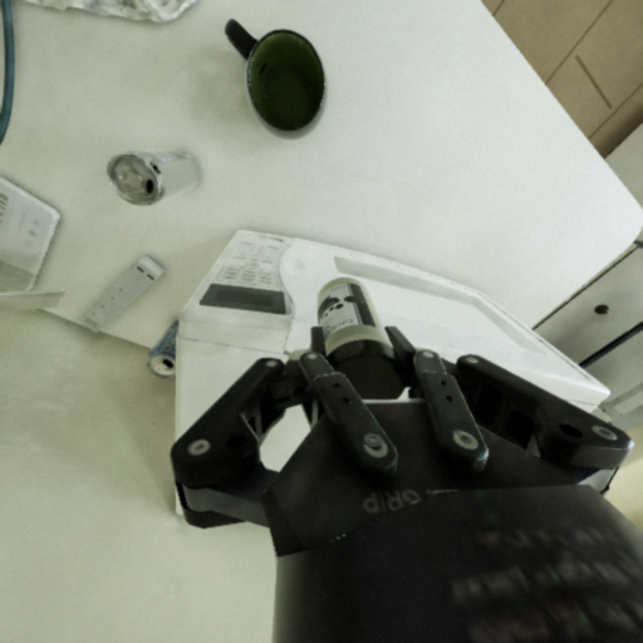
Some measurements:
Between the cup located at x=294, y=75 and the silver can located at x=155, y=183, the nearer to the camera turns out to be the silver can.
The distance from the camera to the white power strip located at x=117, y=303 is 52.1 cm.
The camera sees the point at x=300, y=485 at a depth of 6.8 cm.
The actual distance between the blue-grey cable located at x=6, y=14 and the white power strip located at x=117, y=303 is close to 38.7 cm.
